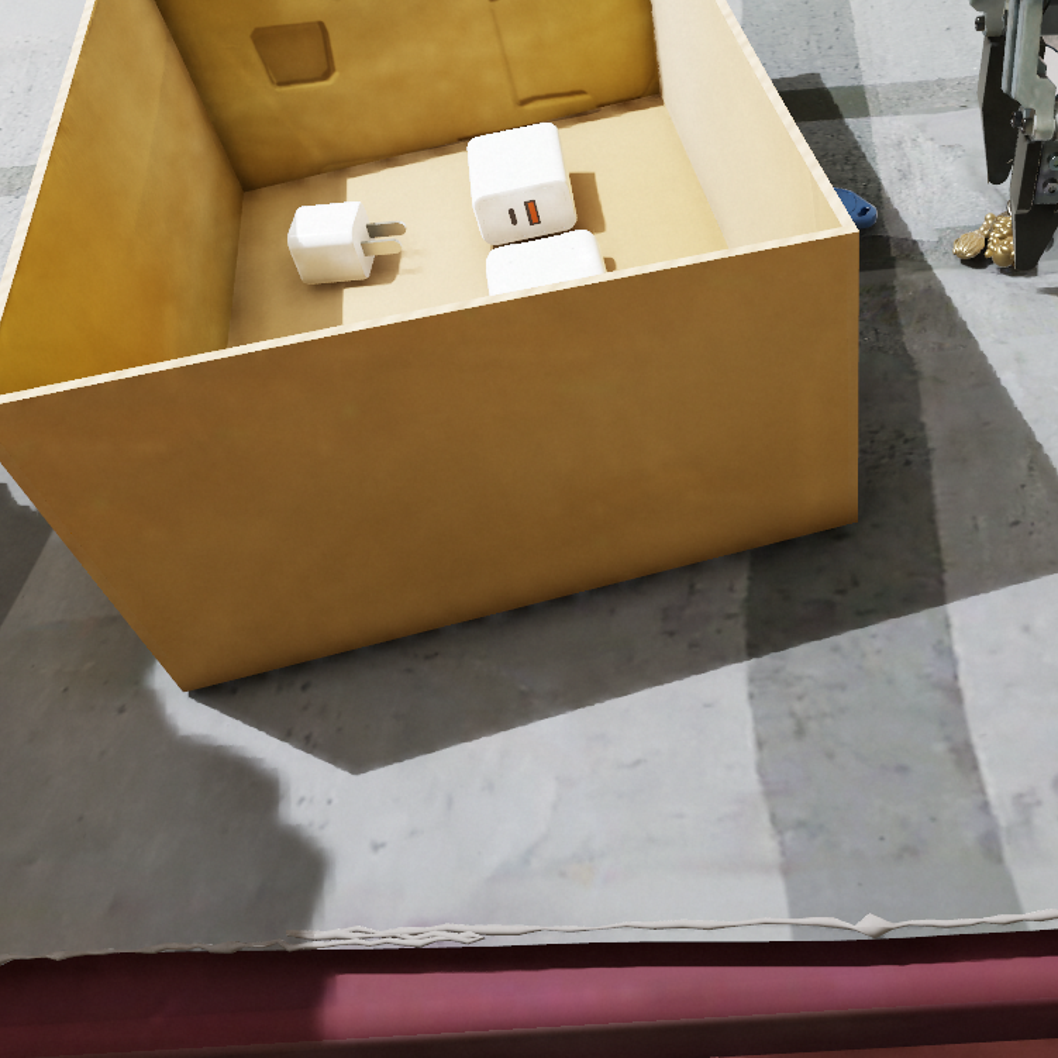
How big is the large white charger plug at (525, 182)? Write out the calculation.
Real span: about 4.0 cm
Opposite edges: (472, 194), (569, 173)
Span in the image = sqrt((569 - 472)^2 + (194 - 173)^2) = 99 px
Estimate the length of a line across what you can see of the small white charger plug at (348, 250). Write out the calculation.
Real span: about 3.1 cm
Opposite edges: (344, 203), (351, 280)
Span in the image = sqrt((351 - 344)^2 + (280 - 203)^2) = 77 px
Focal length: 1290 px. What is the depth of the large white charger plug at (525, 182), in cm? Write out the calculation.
Distance = focal length * real span / span in the image = 1290 * 4.0 / 99 = 52.1 cm
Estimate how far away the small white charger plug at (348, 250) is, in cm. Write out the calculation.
Distance = focal length * real span / span in the image = 1290 * 3.1 / 77 = 51.9 cm
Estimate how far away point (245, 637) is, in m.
0.382
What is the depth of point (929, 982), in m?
0.316
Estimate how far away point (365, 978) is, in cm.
33.4
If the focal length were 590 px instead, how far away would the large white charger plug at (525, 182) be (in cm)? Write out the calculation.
Distance = focal length * real span / span in the image = 590 * 4.0 / 99 = 23.8 cm
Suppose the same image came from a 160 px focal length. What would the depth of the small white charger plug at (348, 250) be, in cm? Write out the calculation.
Distance = focal length * real span / span in the image = 160 * 3.1 / 77 = 6.4 cm
